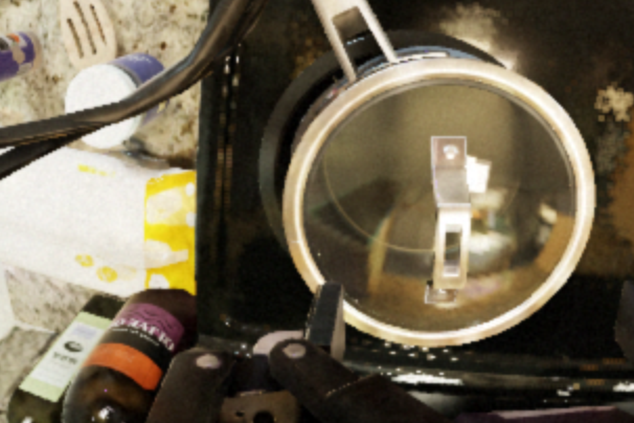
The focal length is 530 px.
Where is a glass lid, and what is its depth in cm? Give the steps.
Pixel: (484, 243)
Opposite edges: (282, 201), (593, 201)
Size in the image = 593 - 282 = 311 px
Real size ≈ 17.5 cm
Distance = focal length × real size / size in the image = 530 × 17.5 / 311 = 29.8 cm
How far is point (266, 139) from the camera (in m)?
0.399
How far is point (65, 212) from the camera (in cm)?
42.1
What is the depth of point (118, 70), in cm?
36.1
